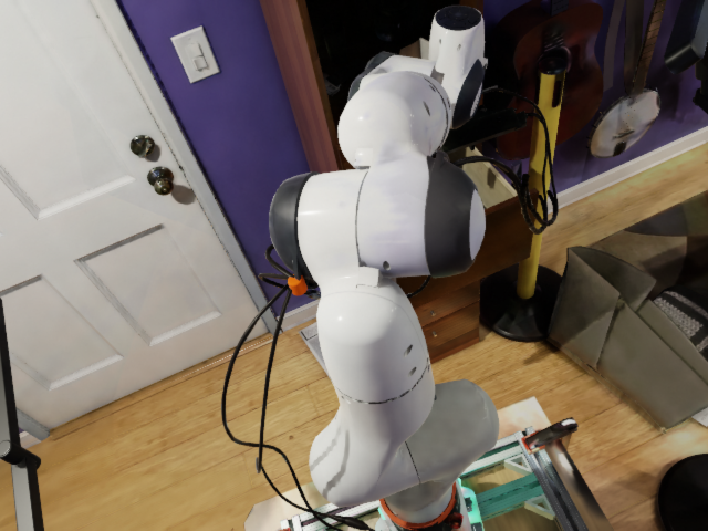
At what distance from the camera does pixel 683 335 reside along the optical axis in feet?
6.19

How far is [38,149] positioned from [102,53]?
0.31m

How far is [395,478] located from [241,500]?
136.4 cm

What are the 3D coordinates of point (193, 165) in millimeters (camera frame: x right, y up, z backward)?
(-449, 279, -1554)

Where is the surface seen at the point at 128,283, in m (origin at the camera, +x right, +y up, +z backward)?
(-0.732, -0.059, -1.805)

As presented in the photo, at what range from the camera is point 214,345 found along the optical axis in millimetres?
2177

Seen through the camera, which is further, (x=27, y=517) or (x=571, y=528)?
(x=571, y=528)

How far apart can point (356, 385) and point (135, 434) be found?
1816mm

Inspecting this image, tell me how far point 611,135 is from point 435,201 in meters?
1.84

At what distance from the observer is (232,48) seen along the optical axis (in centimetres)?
138.4

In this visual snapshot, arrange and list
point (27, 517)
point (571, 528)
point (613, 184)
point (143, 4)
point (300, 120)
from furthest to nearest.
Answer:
point (613, 184) > point (300, 120) > point (143, 4) > point (571, 528) > point (27, 517)

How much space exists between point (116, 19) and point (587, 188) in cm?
193.3

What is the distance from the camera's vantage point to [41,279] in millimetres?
1658

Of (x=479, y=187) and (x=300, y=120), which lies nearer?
(x=479, y=187)

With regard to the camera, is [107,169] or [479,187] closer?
[479,187]

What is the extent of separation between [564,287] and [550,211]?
51.3 centimetres

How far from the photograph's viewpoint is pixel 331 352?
1.776 ft

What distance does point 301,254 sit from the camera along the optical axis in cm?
55.6

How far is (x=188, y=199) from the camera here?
165.2 cm

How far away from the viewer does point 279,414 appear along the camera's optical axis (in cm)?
204.2

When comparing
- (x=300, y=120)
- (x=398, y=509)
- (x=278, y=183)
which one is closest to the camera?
(x=398, y=509)

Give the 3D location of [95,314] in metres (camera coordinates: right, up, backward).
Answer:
(-0.849, -0.162, -1.822)

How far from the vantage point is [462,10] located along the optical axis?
0.85 m
